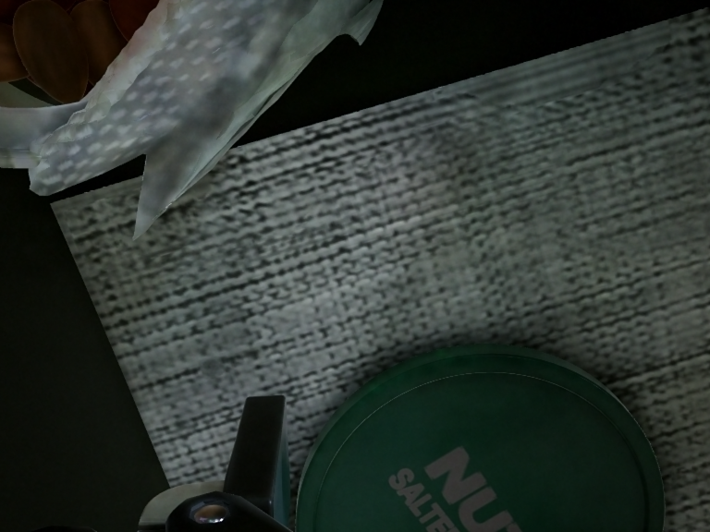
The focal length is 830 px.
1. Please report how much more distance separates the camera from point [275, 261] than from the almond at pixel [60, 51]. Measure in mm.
36
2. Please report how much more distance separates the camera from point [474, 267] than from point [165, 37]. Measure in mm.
74
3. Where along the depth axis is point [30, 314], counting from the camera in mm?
186
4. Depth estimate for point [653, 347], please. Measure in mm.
189
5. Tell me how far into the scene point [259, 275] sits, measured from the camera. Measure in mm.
182
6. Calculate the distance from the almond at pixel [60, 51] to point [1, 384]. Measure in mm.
84
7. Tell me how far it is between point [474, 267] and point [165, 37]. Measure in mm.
95
